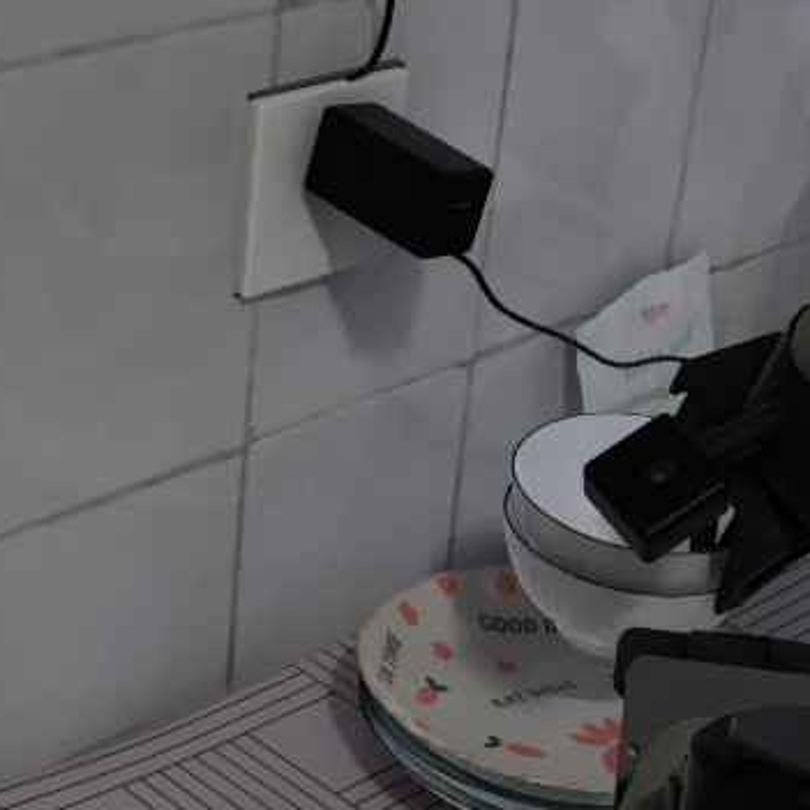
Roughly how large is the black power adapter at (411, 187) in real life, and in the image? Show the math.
Actual size ≈ 7.7 cm
Endpoints: (316, 133), (477, 226)
Size in the image = √((477 − 316)² + (226 − 133)²) = 186 px
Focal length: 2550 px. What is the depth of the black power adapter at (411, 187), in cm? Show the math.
Depth = focal length × actual size ÷ size in the image = 2550 × 7.7 ÷ 186 = 105.6 cm
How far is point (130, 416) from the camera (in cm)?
106.3
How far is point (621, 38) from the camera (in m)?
1.221
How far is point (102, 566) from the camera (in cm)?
109.0
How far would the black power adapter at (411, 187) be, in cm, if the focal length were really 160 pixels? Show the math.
Depth = focal length × actual size ÷ size in the image = 160 × 7.7 ÷ 186 = 6.6 cm
